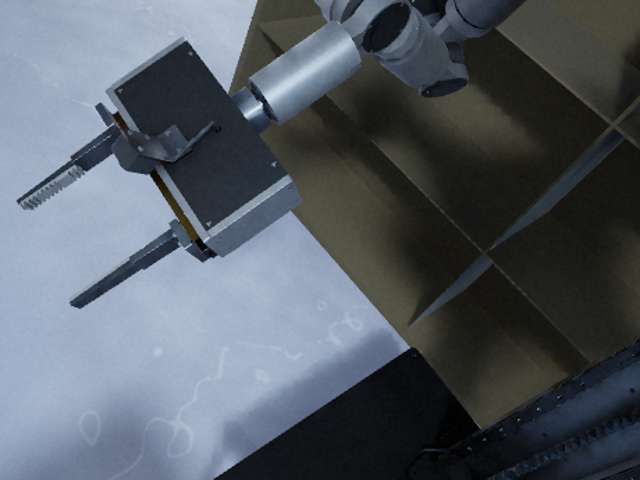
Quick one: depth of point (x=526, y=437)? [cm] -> It's about 78.2 cm away.
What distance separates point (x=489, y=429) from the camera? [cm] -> Somewhere near 79.6 cm.
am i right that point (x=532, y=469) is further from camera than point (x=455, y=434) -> no
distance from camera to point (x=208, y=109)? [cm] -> Around 40.2 cm.
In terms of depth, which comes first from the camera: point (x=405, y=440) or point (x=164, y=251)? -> That's point (x=164, y=251).
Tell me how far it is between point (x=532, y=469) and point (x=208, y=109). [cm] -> roughly 67.6 cm
